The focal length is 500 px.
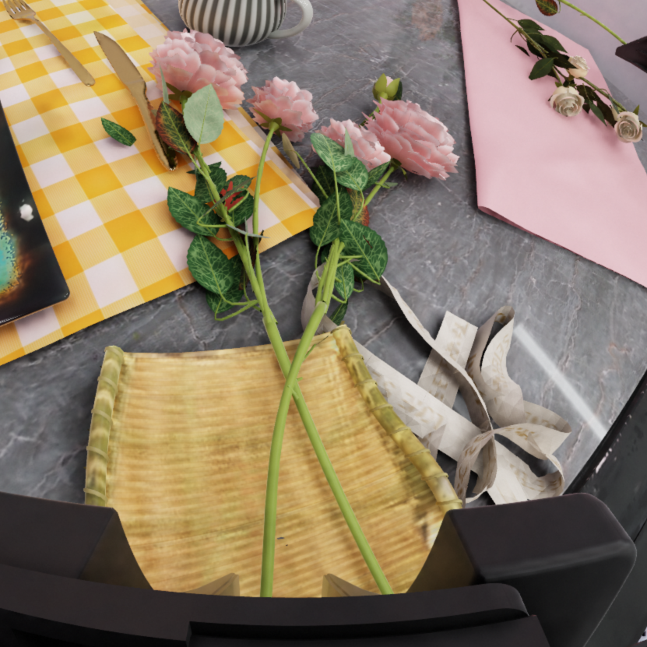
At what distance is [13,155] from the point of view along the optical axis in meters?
0.269

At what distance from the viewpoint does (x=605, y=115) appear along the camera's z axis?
55.6 centimetres

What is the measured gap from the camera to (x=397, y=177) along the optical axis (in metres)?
0.392

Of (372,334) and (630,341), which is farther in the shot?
(630,341)

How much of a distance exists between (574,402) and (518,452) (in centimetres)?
7.0

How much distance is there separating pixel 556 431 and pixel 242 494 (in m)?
0.180

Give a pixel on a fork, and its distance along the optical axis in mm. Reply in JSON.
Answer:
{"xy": [80, 71], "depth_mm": 350}

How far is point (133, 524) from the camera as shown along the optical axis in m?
0.204

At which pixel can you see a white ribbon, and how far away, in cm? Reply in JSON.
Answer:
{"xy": [430, 428], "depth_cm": 27.9}

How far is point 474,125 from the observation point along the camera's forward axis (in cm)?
45.2

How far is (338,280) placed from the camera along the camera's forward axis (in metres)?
0.297

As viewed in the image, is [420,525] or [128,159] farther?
[128,159]

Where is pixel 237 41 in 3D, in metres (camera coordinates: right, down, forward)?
(-0.075, -0.262, 0.413)

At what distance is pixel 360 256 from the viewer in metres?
0.309

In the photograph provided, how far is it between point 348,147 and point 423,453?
0.665 feet

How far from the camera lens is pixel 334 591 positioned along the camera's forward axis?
0.117m

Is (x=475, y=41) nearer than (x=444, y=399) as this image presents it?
No

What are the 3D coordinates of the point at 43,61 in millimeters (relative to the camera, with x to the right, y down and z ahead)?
(-242, -229, 351)

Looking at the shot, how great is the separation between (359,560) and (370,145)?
0.265 meters
